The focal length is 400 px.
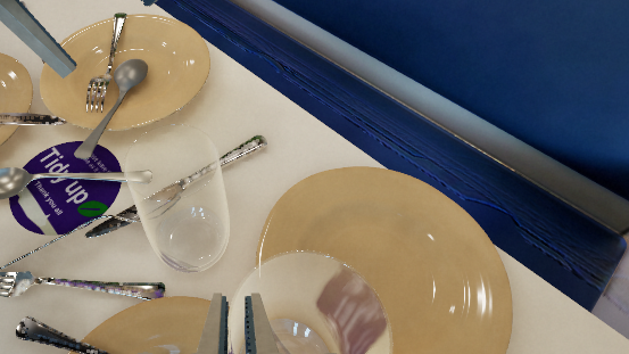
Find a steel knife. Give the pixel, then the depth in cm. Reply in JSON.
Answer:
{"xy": [22, 121], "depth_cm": 42.0}

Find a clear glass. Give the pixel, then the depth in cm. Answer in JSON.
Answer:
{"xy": [155, 178], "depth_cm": 33.9}

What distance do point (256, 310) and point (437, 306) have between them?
0.262m

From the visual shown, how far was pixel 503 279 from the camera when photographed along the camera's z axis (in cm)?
40.6

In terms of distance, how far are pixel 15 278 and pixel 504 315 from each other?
447 mm

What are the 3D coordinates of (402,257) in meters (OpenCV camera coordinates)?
(0.079, 0.077, 0.421)

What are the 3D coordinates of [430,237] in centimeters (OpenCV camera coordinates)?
(10.7, 5.8, 43.1)

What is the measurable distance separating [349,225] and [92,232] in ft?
0.875

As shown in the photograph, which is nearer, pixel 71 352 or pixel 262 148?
pixel 71 352

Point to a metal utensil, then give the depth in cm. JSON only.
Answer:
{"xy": [140, 290], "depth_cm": 35.9}

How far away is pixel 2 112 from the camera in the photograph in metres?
0.435

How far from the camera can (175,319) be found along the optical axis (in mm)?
338

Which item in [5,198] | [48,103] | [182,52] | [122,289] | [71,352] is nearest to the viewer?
[71,352]

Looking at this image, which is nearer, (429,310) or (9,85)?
(429,310)

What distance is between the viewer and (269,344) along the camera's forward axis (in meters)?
0.153

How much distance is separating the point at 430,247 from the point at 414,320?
74 mm

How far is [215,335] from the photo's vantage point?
0.155 m

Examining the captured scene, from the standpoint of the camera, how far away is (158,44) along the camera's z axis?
542mm

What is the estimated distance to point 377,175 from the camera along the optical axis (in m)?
0.451

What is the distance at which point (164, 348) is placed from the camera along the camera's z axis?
329mm
